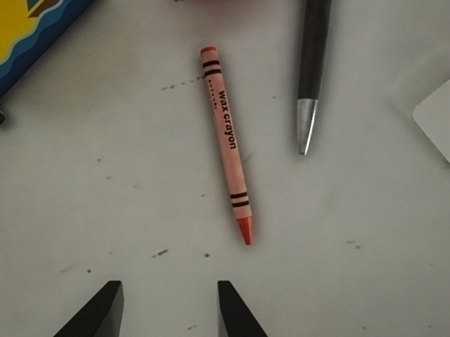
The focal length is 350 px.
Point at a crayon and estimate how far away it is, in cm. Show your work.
Position in the image: (229, 136)
Edges: (207, 47), (249, 245)
Apparent size = √((249 − 207)² + (245 − 47)²) = 202 px
True size ≈ 9.2 cm
Depth = focal length × true size / apparent size = 350 × 9.2 / 202 = 15.9 cm
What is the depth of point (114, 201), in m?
0.167
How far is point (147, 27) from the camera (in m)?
0.167
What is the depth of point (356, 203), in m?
0.168
